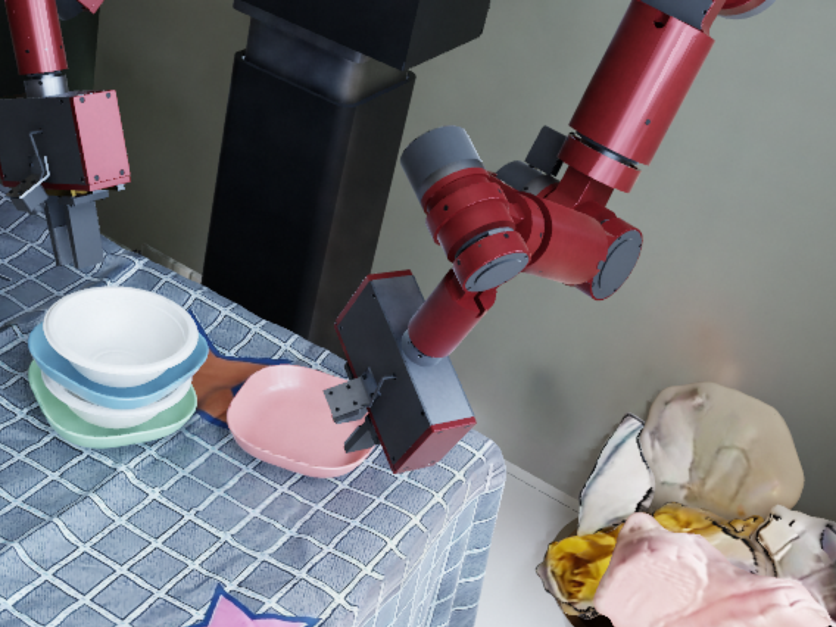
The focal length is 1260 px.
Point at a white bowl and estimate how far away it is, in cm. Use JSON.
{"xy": [147, 337], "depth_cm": 121.7}
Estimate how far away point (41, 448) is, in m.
1.15
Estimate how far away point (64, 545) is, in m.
1.06
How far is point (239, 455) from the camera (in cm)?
120.5
